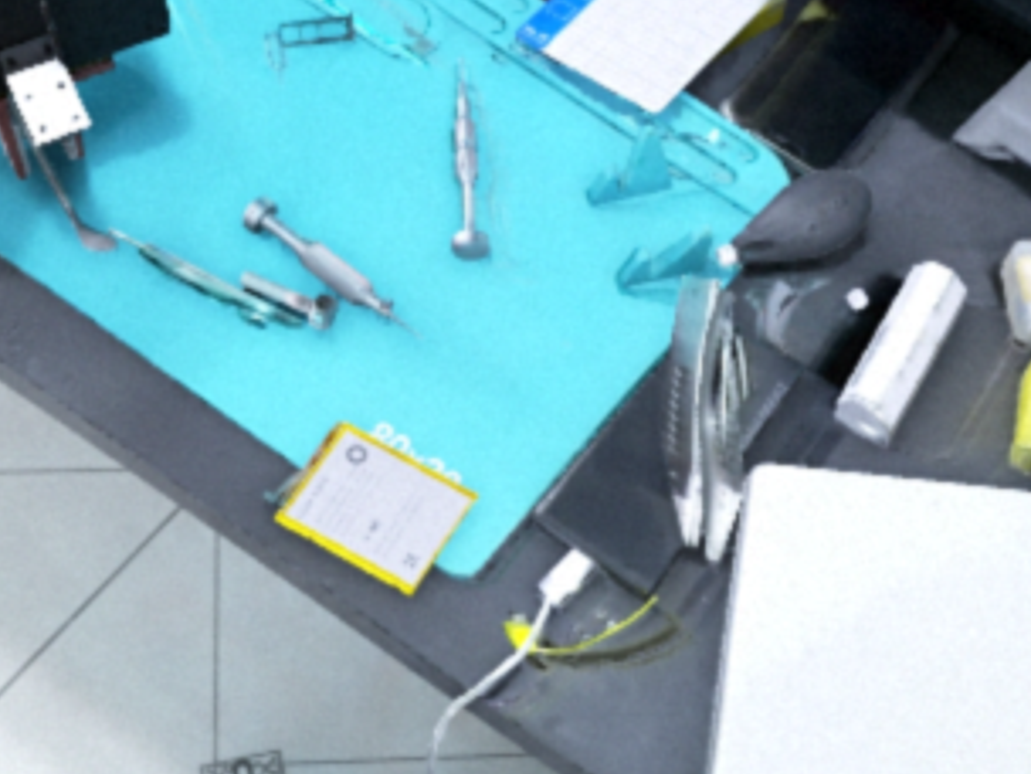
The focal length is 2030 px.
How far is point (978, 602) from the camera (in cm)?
97.8
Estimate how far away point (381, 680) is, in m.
1.876
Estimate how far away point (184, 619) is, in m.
1.877
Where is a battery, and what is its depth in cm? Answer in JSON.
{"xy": [364, 517], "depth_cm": 98.9}
